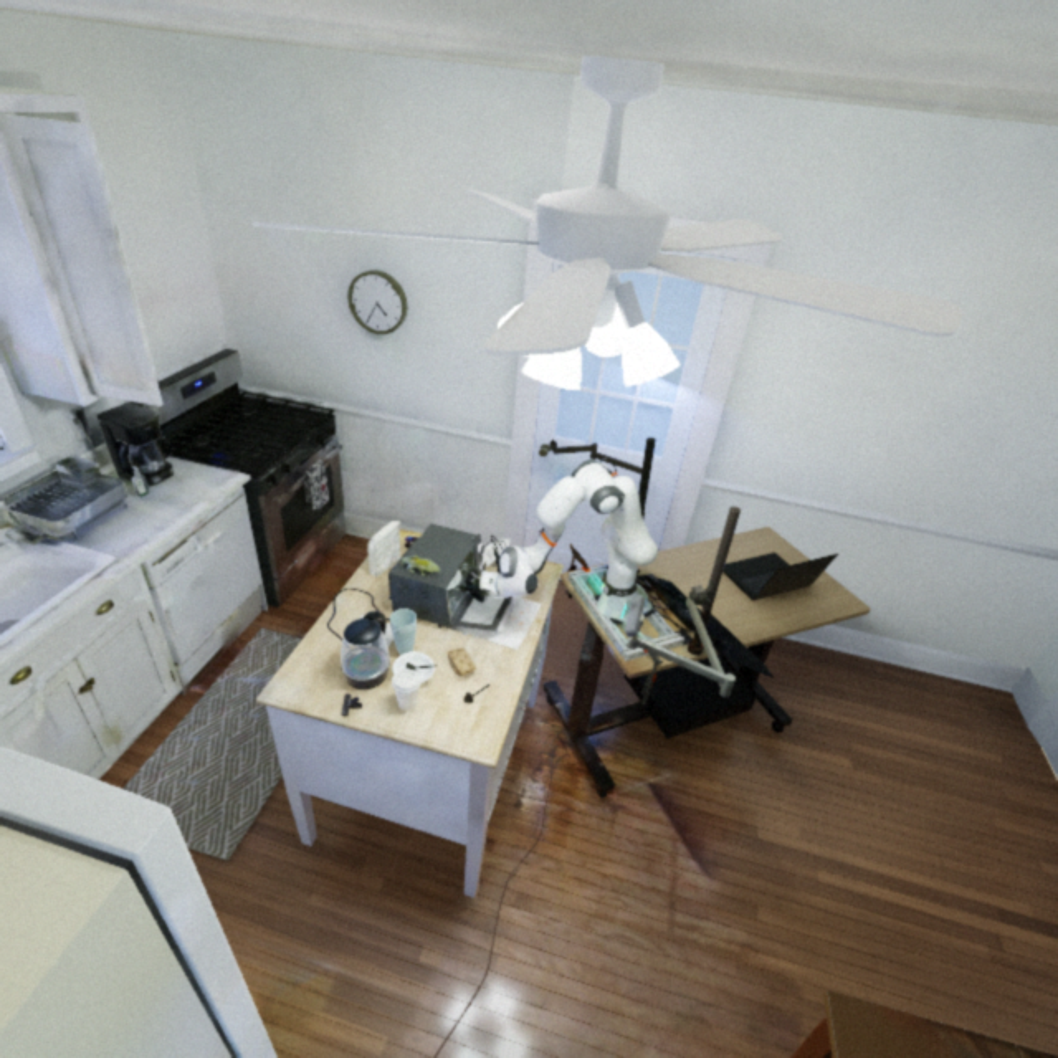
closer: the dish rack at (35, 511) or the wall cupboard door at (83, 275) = the wall cupboard door
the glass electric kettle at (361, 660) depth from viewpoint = 7 ft
